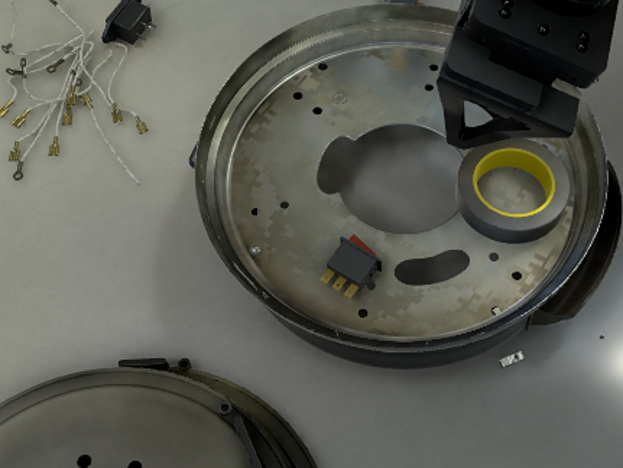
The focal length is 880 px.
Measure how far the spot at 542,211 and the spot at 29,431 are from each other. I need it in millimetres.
310 mm

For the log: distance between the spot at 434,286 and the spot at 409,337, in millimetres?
34 mm

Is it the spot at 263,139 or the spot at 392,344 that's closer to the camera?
The spot at 392,344

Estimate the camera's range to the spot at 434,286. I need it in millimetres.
497 mm

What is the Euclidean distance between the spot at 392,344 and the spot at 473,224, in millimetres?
92 mm

